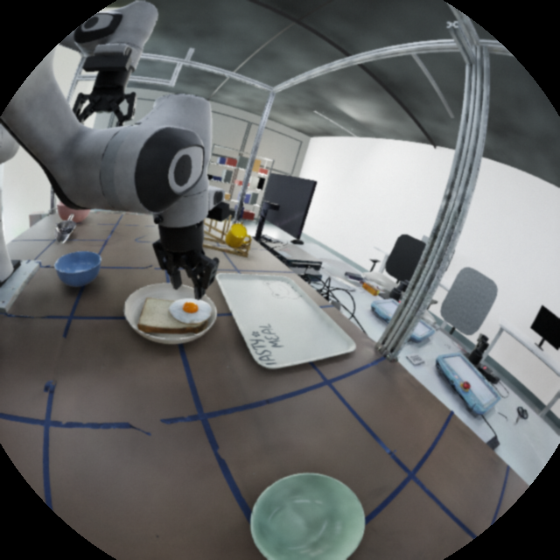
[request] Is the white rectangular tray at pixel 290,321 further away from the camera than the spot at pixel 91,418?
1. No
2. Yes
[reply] 2
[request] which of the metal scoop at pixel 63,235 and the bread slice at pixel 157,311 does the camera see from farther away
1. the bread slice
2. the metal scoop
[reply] 2
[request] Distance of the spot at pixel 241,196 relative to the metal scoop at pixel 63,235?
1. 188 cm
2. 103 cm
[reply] 2
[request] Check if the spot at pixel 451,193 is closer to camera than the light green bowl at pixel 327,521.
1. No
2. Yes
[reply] 1
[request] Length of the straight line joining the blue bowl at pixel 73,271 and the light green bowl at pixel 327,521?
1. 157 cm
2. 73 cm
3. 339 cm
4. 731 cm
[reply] 2
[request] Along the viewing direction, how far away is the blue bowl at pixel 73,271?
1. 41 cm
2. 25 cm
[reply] 1
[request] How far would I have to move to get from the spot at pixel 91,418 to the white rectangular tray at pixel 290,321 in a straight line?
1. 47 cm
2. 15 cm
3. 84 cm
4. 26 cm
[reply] 1
